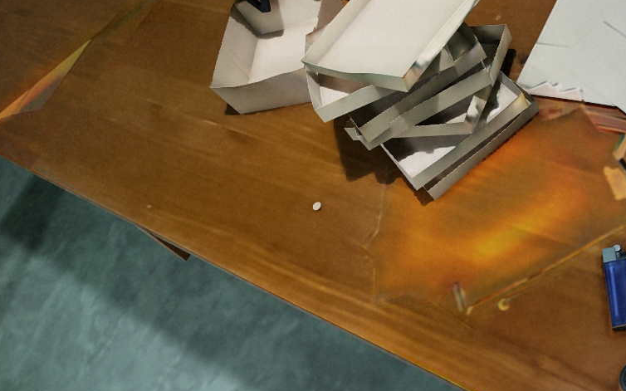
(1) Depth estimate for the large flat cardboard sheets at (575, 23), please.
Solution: 103.7 cm
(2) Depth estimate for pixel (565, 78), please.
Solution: 100.4 cm
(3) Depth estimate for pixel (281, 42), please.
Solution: 130.2 cm
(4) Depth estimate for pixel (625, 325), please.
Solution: 82.2 cm
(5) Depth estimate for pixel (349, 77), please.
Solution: 96.0 cm
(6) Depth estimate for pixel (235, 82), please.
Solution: 126.9 cm
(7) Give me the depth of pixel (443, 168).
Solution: 98.6 cm
